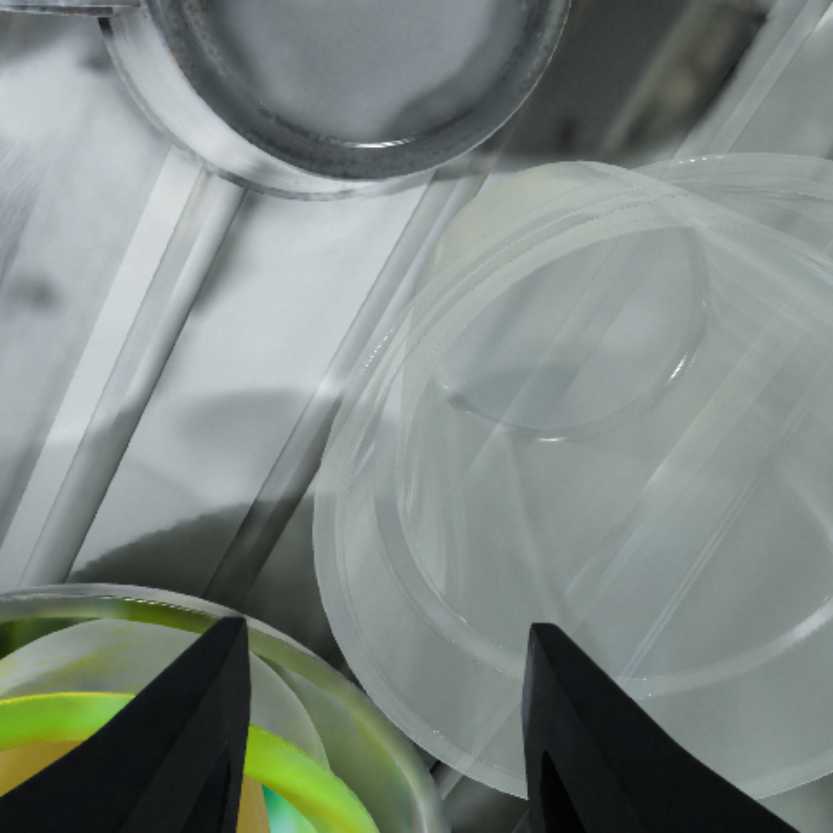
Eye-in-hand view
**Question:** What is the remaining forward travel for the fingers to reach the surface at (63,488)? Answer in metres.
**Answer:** 0.125

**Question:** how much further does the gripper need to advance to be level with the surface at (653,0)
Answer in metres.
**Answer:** 0.138

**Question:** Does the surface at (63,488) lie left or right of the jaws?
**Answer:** left

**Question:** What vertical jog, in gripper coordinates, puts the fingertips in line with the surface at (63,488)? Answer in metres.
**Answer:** down 0.053

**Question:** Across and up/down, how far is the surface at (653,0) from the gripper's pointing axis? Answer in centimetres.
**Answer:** right 5.8 / up 6.6

